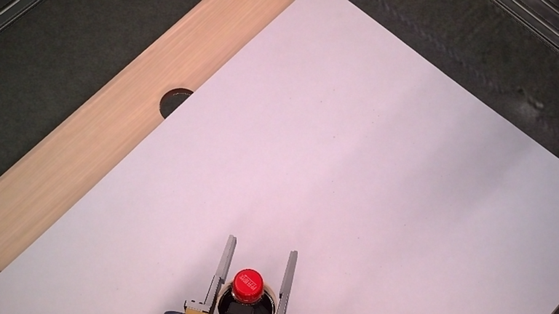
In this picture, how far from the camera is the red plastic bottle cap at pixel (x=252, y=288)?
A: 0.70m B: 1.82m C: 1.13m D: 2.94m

C: 1.13m

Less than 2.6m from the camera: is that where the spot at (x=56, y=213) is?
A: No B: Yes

B: Yes

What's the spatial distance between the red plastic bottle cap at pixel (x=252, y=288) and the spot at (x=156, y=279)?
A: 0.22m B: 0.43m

A: 0.22m

